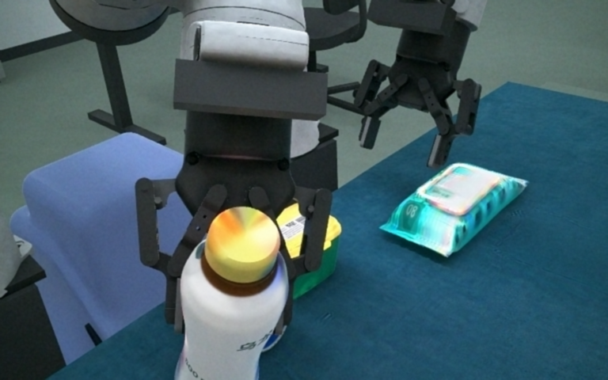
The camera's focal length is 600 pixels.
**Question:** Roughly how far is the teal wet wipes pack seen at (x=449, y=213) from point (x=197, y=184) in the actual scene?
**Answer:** 38.6 centimetres.

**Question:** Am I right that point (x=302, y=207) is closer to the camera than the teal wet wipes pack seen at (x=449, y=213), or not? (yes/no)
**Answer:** Yes.

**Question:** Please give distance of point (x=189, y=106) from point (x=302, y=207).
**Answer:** 11.8 centimetres.

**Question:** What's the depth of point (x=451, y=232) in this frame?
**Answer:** 68.4 centimetres.

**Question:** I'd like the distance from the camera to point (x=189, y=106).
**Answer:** 35.2 centimetres.

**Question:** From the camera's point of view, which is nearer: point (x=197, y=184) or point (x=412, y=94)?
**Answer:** Point (x=197, y=184).

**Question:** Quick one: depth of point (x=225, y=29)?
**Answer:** 33.8 centimetres.

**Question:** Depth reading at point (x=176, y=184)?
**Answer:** 40.6 centimetres.

